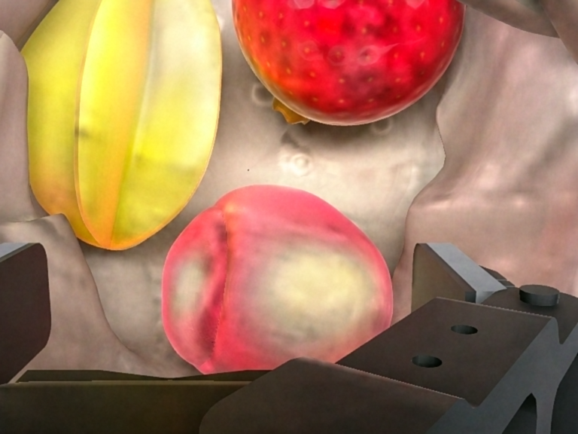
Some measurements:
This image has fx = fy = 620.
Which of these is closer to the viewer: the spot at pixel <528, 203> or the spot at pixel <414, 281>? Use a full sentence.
When the spot at pixel <528, 203> and the spot at pixel <414, 281> are compared by distance to the camera, the closer is the spot at pixel <414, 281>.
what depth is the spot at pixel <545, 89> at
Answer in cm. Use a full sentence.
The camera's distance to the spot at pixel <545, 89> comes out to 16.2 cm.
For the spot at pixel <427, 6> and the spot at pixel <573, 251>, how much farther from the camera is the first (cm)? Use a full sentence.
The distance from the camera to the spot at pixel <427, 6> minus the distance to the spot at pixel <573, 251> comes out to 2.9 cm.
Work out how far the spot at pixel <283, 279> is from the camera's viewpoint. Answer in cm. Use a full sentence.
The range from the camera to the spot at pixel <283, 279> is 16.4 cm.
